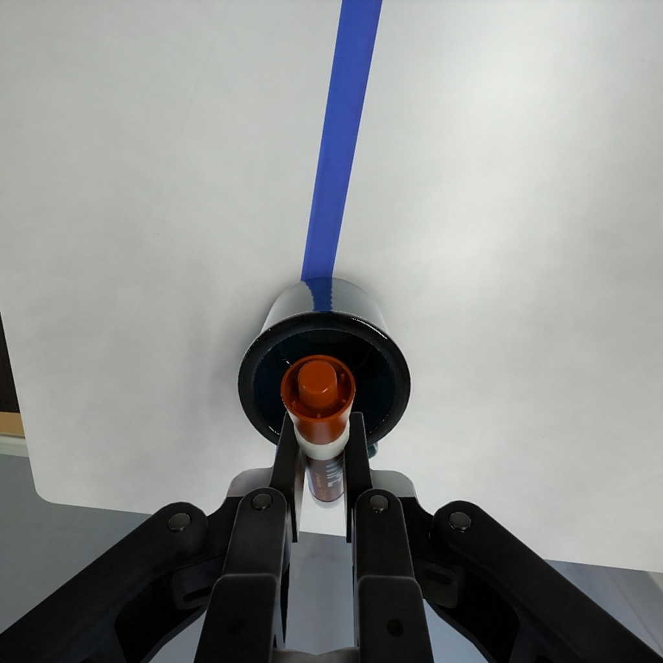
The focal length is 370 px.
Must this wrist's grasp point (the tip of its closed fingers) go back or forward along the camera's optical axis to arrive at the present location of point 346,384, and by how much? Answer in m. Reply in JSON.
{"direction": "back", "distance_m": 0.040}

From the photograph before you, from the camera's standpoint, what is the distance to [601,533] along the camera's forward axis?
40.8 centimetres

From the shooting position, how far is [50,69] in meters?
0.235

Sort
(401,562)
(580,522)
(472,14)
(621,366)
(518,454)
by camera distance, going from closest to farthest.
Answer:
1. (401,562)
2. (472,14)
3. (621,366)
4. (518,454)
5. (580,522)

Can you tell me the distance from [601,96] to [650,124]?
4.0cm

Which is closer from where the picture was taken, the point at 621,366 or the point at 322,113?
the point at 322,113

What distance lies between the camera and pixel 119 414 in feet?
1.120

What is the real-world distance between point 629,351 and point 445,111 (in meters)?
0.252

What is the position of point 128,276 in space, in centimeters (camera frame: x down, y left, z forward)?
(-4.2, 15.8, 28.9)

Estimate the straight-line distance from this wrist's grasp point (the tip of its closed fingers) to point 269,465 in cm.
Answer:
25.4

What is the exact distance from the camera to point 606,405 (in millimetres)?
340

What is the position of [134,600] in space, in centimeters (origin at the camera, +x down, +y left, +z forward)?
(6.1, 4.5, 8.5)

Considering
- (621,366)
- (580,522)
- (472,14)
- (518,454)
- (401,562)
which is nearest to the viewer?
(401,562)

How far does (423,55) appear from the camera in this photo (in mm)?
232

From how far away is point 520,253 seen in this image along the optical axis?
11.14 inches

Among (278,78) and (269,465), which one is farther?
(269,465)

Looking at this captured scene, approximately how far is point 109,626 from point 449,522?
0.073m

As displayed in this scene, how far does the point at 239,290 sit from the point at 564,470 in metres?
0.358

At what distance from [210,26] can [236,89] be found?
0.035 metres

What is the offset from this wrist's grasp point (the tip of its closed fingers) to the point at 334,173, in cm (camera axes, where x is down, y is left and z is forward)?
(-14.9, -0.5, 12.2)

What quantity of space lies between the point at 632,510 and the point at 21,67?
0.645 metres

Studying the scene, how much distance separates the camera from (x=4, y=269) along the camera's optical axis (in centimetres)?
28.6

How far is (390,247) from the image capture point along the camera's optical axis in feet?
0.921

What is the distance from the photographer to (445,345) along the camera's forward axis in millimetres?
314

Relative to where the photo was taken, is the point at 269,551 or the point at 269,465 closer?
the point at 269,551

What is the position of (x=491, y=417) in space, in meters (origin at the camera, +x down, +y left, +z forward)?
(0.080, -0.148, 0.345)

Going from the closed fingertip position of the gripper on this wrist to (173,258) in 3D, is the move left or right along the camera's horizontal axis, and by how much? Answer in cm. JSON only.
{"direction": "left", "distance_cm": 11.7}
